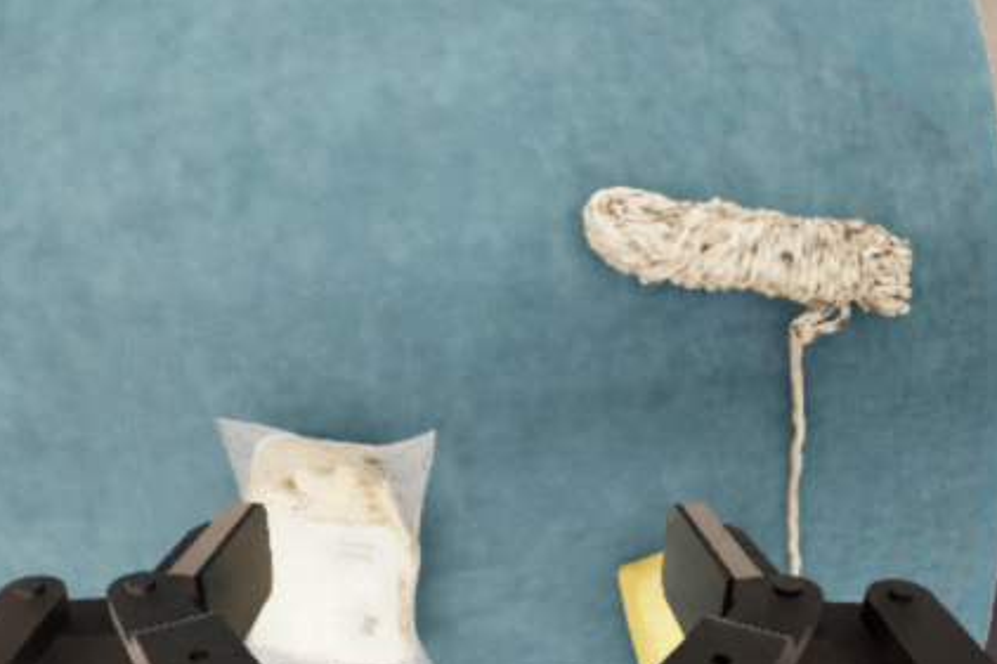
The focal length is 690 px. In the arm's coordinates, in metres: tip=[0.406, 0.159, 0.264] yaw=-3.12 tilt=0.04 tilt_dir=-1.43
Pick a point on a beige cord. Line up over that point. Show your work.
Beige cord: at (792, 341)
Spot straight below the gripper: (474, 386)
Offset right in the picture ≈ 0.158 m
Offset up in the picture ≈ 0.023 m
Picture right, in the arm's axes = (cos(yaw), sin(yaw)) = (cos(-3.12), sin(-3.12)) = (-1.000, -0.022)
Picture up, in the arm's axes = (-sin(yaw), cos(yaw)) = (0.022, -1.000)
Move = offset right × picture right + offset up × picture up = 0.158 × (-1.000, -0.022) + 0.023 × (0.022, -1.000) = (-0.157, -0.026) m
Target = tip + move = (0.406, 0.159) + (-0.157, -0.026) = (0.249, 0.133) m
Distance to move = √((-0.157)² + (-0.026)²) = 0.159 m
Lined up before moving (within 0.02 m)? 0.159 ≥ 0.02, so no
